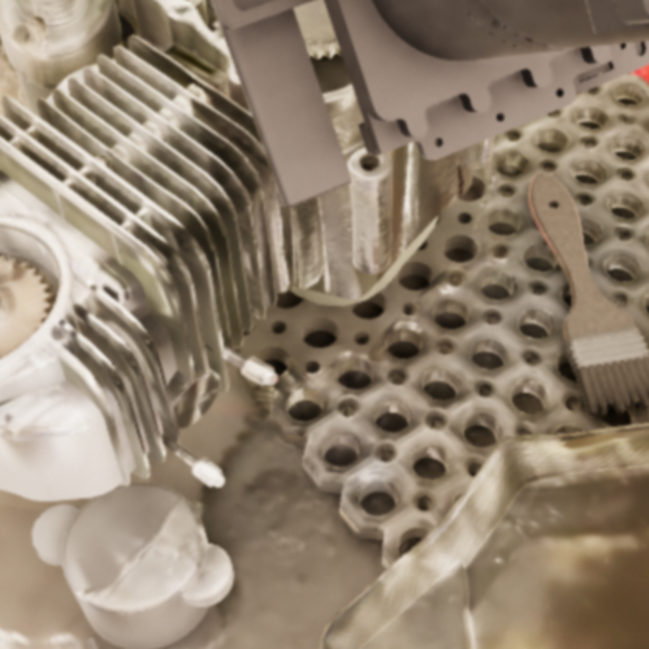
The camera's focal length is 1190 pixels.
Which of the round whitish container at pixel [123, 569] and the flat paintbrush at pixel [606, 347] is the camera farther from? The flat paintbrush.
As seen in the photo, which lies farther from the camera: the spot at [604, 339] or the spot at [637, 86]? The spot at [637, 86].
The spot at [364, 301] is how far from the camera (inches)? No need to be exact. Roughly 31 inches.
